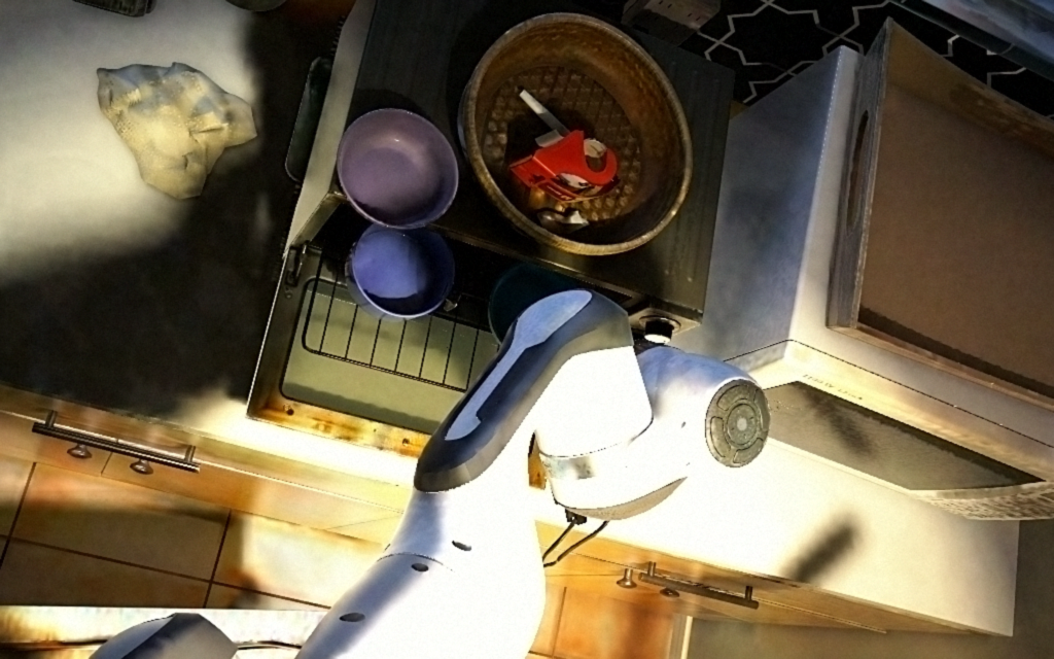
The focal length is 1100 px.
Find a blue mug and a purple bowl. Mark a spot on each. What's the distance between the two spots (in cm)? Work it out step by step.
Blue mug: at (408, 278), depth ~ 115.1 cm
Purple bowl: at (383, 185), depth ~ 104.6 cm
Gap in the image plane ~ 8.4 cm
Depth gap = 115.1 - 104.6 = 10.5 cm
Straight-line distance = sqrt(gap in the image plane**2 + depth gap**2) = sqrt(8.4**2 + 10.5**2) = 13.4 cm
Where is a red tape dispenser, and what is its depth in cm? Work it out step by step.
Pixel: (559, 153)
Edge pixels: (538, 136), (597, 196)
Size in pixels = sqrt((597 - 538)**2 + (196 - 136)**2) = 84 px
Physical size ~ 8.5 cm
Depth = focal length * physical size / size in pixels = 1100 * 8.5 / 84 = 111.3 cm
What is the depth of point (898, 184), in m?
1.24
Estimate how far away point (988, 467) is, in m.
1.29
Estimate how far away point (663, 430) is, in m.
0.84
